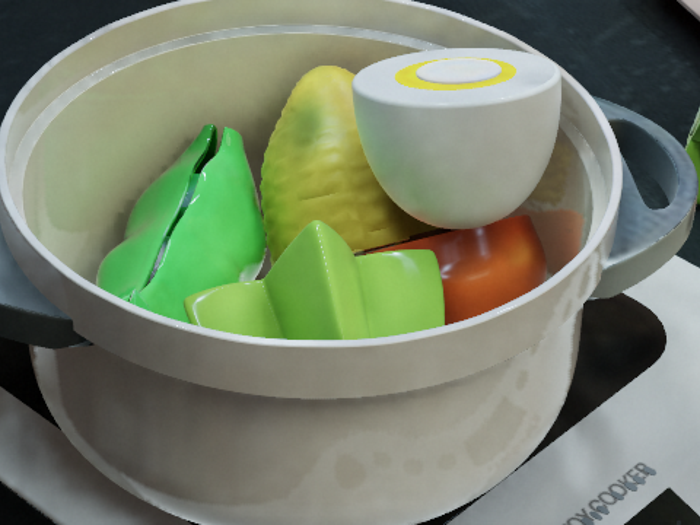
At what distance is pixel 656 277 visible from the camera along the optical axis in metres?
0.461

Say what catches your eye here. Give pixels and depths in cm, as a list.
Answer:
- white egg (461, 124): 39.0 cm

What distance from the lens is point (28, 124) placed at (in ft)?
1.336

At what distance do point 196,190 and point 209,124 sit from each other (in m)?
0.021

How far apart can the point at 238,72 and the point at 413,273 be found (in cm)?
7.0

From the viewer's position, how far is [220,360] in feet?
1.154

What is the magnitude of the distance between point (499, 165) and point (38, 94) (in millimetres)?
90

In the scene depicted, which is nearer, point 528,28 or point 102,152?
point 102,152

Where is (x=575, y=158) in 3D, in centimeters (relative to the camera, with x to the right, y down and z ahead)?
(4.4, -2.0, 41.1)

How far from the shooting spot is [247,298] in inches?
15.45

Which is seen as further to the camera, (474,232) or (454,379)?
(474,232)

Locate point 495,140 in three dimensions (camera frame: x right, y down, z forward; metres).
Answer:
(0.027, -0.022, 0.393)

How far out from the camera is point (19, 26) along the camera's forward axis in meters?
0.597

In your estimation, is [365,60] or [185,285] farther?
[365,60]

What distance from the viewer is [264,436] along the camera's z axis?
0.366 metres

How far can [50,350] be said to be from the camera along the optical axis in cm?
38.8

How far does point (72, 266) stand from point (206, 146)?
0.037m

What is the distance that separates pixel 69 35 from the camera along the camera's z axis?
59.4 cm
